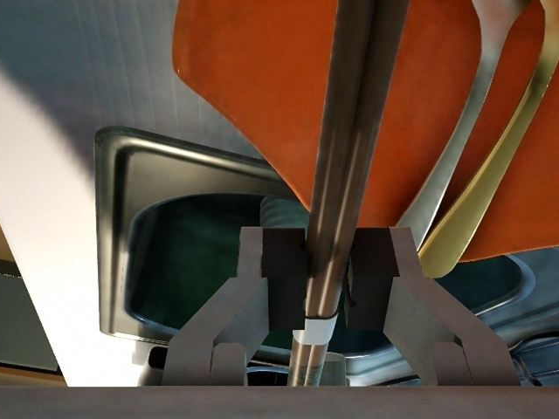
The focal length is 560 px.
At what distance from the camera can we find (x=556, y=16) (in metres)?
0.151

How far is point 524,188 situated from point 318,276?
4.70 inches

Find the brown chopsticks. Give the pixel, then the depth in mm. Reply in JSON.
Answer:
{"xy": [346, 179], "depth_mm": 94}

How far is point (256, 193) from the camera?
375 millimetres

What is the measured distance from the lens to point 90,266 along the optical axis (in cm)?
55.7

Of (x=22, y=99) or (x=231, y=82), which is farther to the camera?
(x=22, y=99)

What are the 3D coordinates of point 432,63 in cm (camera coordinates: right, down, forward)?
(5.4, -5.1, 19.7)

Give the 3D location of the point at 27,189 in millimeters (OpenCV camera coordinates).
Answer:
(-184, -14, 411)

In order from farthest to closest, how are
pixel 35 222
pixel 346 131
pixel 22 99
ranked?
1. pixel 35 222
2. pixel 22 99
3. pixel 346 131

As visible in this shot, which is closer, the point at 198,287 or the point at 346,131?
the point at 346,131

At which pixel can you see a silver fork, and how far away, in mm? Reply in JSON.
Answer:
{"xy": [436, 187], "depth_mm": 188}

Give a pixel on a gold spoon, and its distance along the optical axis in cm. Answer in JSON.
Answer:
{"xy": [458, 216], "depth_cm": 19.6}

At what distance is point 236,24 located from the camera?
135 millimetres

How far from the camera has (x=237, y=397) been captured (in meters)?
0.084

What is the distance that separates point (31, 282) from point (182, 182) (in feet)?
1.144

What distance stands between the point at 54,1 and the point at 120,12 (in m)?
0.028

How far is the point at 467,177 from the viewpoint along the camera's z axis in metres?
0.213

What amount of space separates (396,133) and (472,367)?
0.395 feet

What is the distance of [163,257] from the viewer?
0.783 metres

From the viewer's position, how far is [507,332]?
0.599 meters
